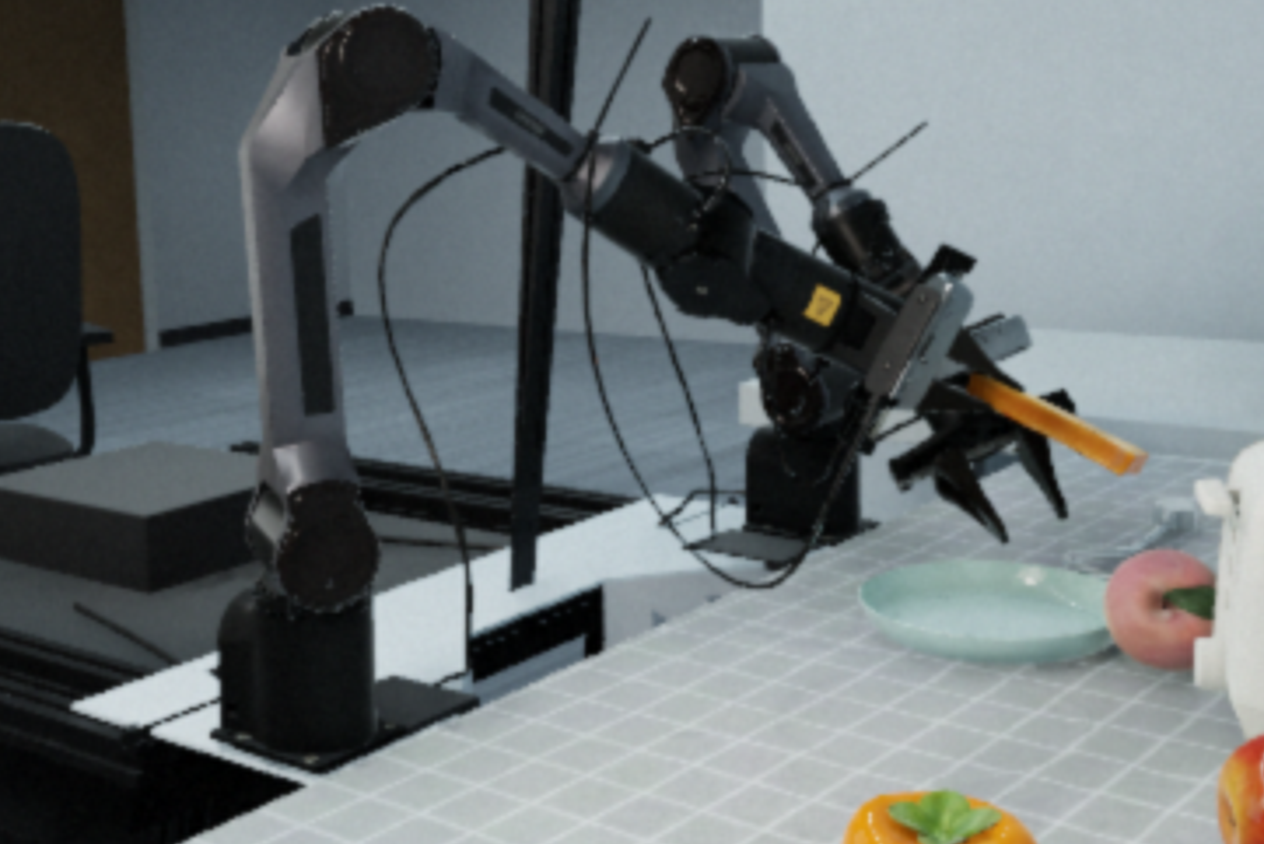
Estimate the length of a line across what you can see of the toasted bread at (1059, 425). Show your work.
True size ≈ 13.2 cm
Opposite edges: (970, 379), (1140, 468)
Apparent size = √((1140 − 970)² + (468 − 379)²) = 192 px
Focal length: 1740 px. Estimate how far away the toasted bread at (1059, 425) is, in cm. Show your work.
Distance = focal length × true size ÷ apparent size = 1740 × 13.2 ÷ 192 = 119.6 cm
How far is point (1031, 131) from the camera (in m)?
2.391
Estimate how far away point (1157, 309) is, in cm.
230.8
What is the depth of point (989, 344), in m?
1.277
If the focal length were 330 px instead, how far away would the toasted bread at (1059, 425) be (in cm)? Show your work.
Distance = focal length × true size ÷ apparent size = 330 × 13.2 ÷ 192 = 22.7 cm
